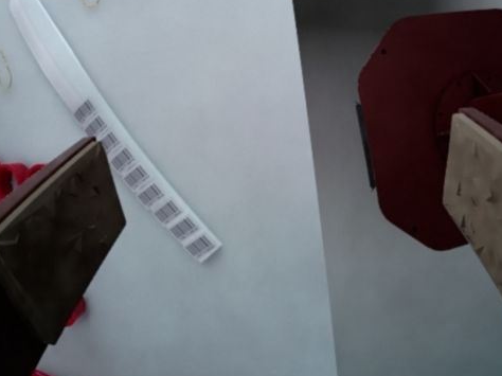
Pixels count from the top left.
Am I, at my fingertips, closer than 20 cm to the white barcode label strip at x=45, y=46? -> no
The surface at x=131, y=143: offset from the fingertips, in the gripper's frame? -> 12.2 cm left; 6.6 cm down; 17.5 cm forward
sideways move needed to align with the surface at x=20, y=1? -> 26.3 cm left
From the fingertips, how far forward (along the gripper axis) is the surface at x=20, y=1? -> 22.5 cm
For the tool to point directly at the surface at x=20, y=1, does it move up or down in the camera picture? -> up
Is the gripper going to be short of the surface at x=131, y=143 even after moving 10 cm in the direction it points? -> yes
